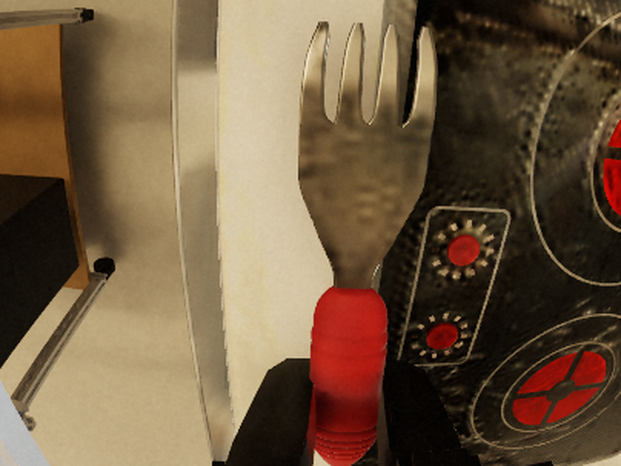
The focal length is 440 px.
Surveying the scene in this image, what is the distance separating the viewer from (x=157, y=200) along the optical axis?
71.5 cm

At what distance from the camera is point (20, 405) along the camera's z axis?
20.0 centimetres

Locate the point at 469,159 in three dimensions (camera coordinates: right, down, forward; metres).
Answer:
(0.048, -0.022, 0.124)

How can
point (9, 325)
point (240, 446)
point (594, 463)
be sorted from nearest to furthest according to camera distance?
point (240, 446) → point (594, 463) → point (9, 325)

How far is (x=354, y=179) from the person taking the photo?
0.308 feet

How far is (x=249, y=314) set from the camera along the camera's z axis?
0.514 ft

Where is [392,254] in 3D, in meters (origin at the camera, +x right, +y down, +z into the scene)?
(0.026, 0.007, 0.140)

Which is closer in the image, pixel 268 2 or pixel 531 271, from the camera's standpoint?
pixel 268 2

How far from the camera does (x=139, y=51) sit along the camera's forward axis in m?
0.60

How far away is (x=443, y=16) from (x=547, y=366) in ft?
0.49

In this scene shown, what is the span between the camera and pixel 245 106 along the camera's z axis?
12.2cm

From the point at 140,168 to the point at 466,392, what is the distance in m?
0.65

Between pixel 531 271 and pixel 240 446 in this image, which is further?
pixel 531 271

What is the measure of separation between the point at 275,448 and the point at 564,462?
0.712 feet

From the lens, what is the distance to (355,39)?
7.6 centimetres

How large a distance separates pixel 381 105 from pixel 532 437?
19.7 centimetres

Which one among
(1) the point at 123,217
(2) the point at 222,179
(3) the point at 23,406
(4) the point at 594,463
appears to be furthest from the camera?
(1) the point at 123,217

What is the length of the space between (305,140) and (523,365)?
0.14 m

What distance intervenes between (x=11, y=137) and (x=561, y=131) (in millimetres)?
724

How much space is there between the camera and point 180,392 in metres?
0.93

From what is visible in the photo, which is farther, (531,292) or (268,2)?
(531,292)

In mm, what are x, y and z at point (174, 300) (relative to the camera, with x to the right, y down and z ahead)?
(-260, 132, 811)

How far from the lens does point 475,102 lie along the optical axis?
0.381ft
